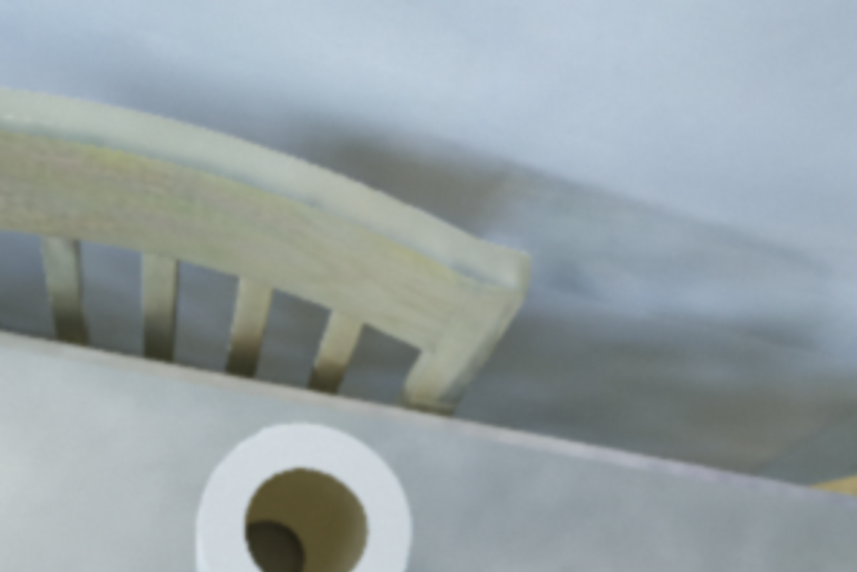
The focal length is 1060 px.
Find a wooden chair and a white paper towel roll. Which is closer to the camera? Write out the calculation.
Wooden chair: pixel (85, 180), depth: about 58.4 cm
White paper towel roll: pixel (315, 489), depth: about 47.5 cm
Compare the depths: 47.5 < 58.4
Answer: white paper towel roll
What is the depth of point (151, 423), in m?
0.671
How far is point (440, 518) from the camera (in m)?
0.706
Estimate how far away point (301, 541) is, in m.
0.676
